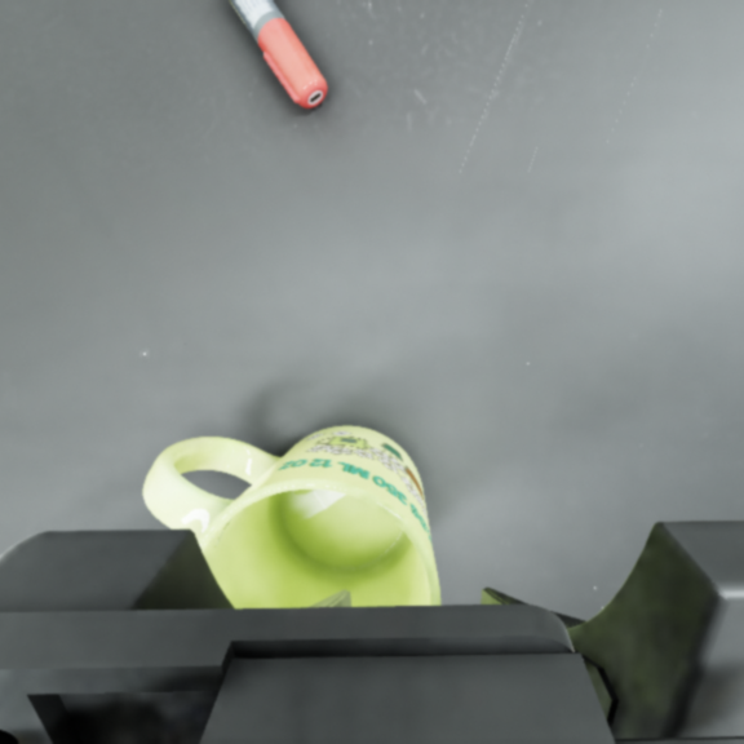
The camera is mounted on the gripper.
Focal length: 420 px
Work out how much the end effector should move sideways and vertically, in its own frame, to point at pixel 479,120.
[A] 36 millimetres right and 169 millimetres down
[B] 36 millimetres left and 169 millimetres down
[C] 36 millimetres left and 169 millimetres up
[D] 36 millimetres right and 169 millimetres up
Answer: [D]
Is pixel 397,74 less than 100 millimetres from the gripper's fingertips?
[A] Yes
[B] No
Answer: [B]
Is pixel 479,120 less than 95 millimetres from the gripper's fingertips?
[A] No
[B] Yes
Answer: [A]
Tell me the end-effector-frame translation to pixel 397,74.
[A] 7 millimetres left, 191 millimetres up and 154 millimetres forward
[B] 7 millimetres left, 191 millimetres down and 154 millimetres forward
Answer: [A]
